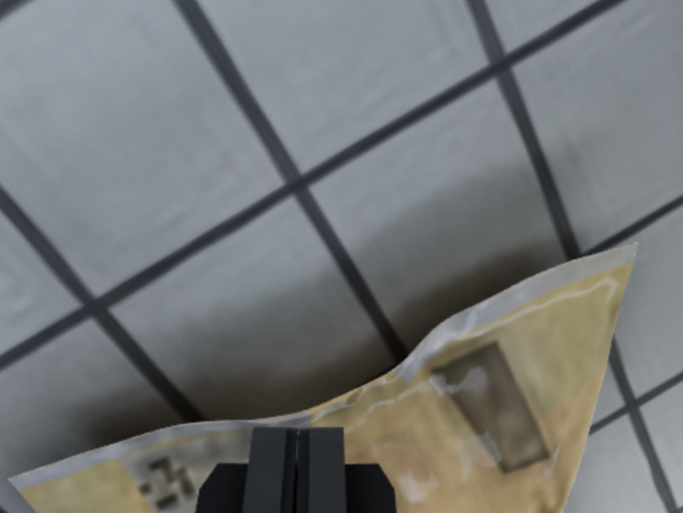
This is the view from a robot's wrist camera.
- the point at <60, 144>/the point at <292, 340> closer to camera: The point at <60, 144>.
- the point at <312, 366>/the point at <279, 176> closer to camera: The point at <279, 176>.
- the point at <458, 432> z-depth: 16.3 centimeters.
